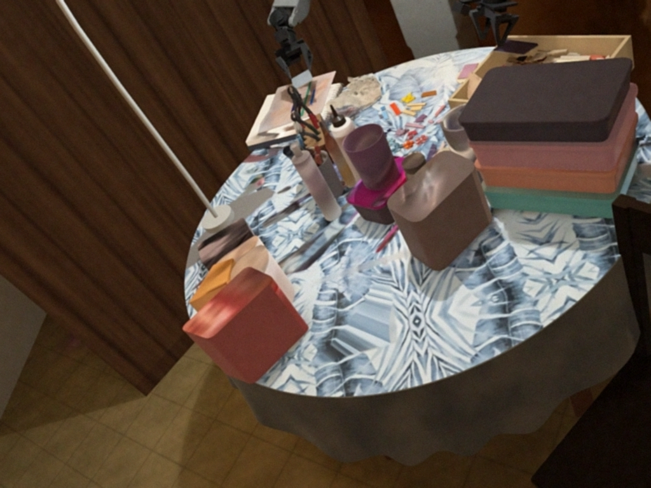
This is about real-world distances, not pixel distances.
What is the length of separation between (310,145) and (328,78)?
432 millimetres

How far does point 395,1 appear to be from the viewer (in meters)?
1.941

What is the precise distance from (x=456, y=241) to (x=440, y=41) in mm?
1050

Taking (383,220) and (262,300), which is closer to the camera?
(262,300)

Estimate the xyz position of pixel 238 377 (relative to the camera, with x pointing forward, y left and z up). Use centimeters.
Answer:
(124.3, 18.4, -28.3)

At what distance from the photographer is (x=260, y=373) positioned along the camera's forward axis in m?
1.233

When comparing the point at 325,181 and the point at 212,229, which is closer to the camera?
the point at 325,181

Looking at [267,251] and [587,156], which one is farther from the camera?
[267,251]

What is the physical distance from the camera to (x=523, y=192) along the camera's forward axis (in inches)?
47.13

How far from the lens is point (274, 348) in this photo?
4.047 feet

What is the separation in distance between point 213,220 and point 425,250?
745mm

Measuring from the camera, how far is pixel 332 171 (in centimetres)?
151.8

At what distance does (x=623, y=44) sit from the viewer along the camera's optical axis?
1.349 m

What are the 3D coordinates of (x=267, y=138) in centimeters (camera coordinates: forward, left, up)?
(189.4, 18.6, 34.2)

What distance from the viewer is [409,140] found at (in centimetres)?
159.7

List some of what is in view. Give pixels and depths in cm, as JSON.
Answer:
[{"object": "red box", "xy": [269, 327], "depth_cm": 120.6}, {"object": "beige cloth rag", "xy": [362, 98], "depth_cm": 181.3}, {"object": "brown tub", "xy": [431, 210], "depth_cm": 114.1}, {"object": "orange box", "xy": [552, 181], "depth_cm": 114.3}, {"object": "pink box", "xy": [580, 158], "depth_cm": 106.1}]

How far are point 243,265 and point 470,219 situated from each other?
50.0 centimetres

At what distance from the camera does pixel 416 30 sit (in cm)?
199.6
